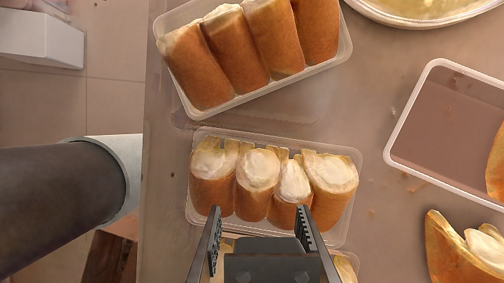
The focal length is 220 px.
For the log: distance between the golden pastry near (458, 275) and the pastry near (196, 66), in centimeters? 38.3 centimeters
Do you think the golden pastry near (458, 275) or the white box is closer to the camera? the golden pastry
What's the grasp width for the pastry near (196, 66), in centimeters? 5.0 centimeters
